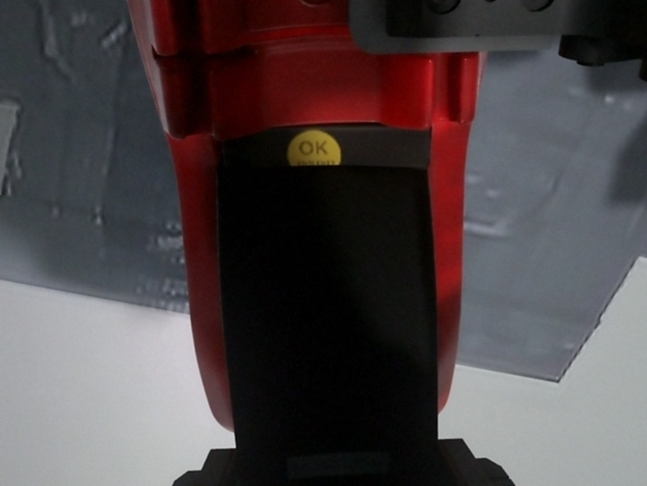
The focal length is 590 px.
- Give me the range from the camera to point (x=480, y=440).
A) 0.165 meters
B) 0.349 meters
- B)
- From this vantage point, how far off is point (x=439, y=441)?
A) 0.142 meters
B) 0.281 meters
C) 0.395 meters
D) 0.199 meters
- A)
- How far is point (x=24, y=441) to point (x=308, y=138)?
A) 0.285 meters
B) 0.189 meters
- A)
- Need the closer of point (x=121, y=130) and point (x=285, y=411) to the camera.
A) point (x=285, y=411)
B) point (x=121, y=130)
- A)
- How far back from the lens is point (x=562, y=340)?
A) 0.314 meters
B) 0.180 meters
- A)
- In the actual world, point (x=285, y=411) is how far from point (x=562, y=340)?
A) 0.222 meters
B) 0.463 meters
- A)
- How far is point (x=121, y=130) to point (x=480, y=440)?
A) 2.587 meters
B) 0.261 meters
C) 0.561 meters
D) 1.204 meters
- B)
- Does the gap between the lens and point (x=24, y=441) exceed 0.46 meters?
A) No
B) Yes
- A)
